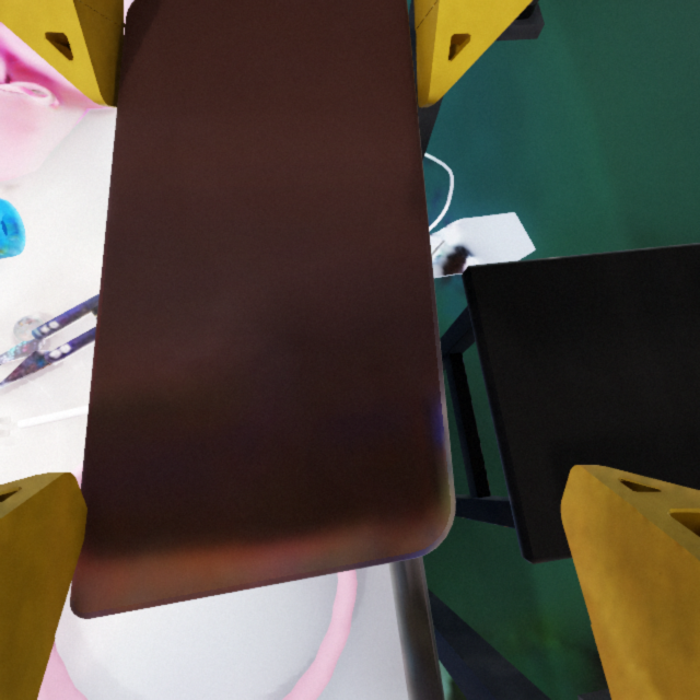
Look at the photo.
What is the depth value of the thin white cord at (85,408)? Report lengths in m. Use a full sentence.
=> The thin white cord at (85,408) is at a depth of 0.258 meters.
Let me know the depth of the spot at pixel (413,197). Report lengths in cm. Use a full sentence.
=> From the viewpoint of this photo, the spot at pixel (413,197) is 12.0 centimeters away.
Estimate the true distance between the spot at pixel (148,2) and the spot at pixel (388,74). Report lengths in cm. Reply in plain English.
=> Straight-line distance, the spot at pixel (148,2) to the spot at pixel (388,74): 6.6 centimeters.
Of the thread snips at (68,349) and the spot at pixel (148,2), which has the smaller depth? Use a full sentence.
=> The thread snips at (68,349) and the spot at pixel (148,2) differ in depth, and the closer of them is the spot at pixel (148,2).
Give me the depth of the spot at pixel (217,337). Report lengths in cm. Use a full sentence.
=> The spot at pixel (217,337) has a depth from the camera of 10.8 centimeters.
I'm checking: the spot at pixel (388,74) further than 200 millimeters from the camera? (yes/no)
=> no
